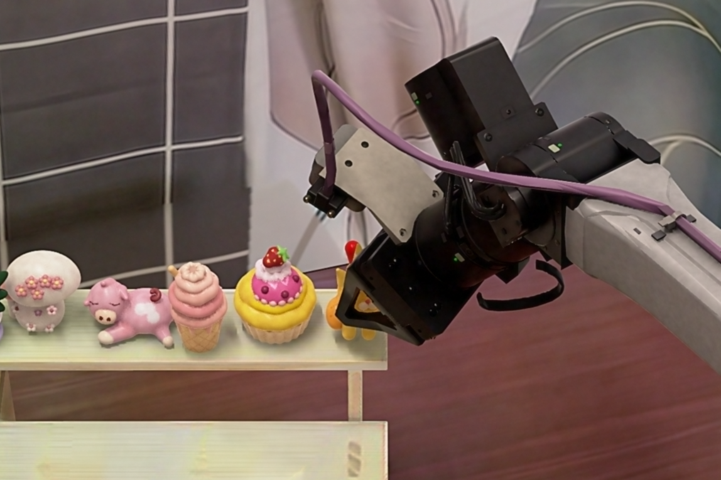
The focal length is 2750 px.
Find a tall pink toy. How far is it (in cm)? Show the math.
Location: (196, 321)
Endpoints: (170, 311), (227, 303)
Size in pixels = √((227 - 170)² + (311 - 303)²) = 58 px
Actual size ≈ 3.8 cm
Depth = focal length · actual size / size in pixels = 2750 · 3.8 / 58 = 180.2 cm
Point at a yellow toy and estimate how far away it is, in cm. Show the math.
Location: (279, 298)
Endpoints: (251, 269), (300, 334)
Size in pixels = √((300 - 251)² + (334 - 269)²) = 81 px
Actual size ≈ 5.4 cm
Depth = focal length · actual size / size in pixels = 2750 · 5.4 / 81 = 183.3 cm
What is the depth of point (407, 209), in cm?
171.3
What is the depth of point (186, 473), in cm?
183.7
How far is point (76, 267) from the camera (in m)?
1.826
